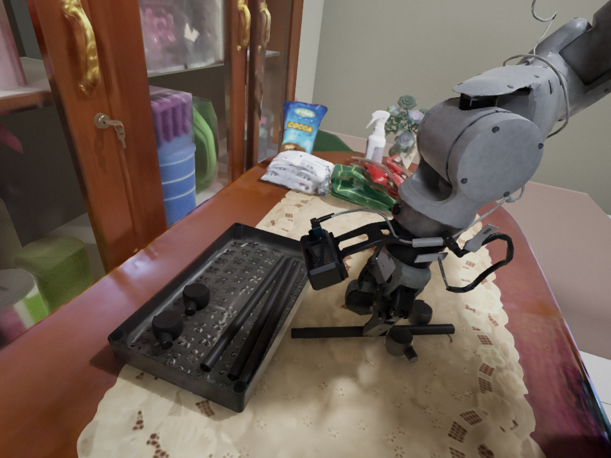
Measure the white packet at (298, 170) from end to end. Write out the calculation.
Physical size: about 14.7 cm
Opposite edges: (270, 161), (329, 180)
Size in pixels = sqrt((329 - 270)^2 + (180 - 161)^2) = 62 px
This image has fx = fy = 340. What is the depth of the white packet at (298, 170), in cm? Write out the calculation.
Distance = focal length * physical size / size in pixels = 340 * 14.7 / 62 = 80.6 cm
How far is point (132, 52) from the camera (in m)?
0.46
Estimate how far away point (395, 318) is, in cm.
37.8
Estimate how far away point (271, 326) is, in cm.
42.7
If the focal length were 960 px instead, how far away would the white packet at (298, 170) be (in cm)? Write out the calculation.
Distance = focal length * physical size / size in pixels = 960 * 14.7 / 62 = 227.6 cm
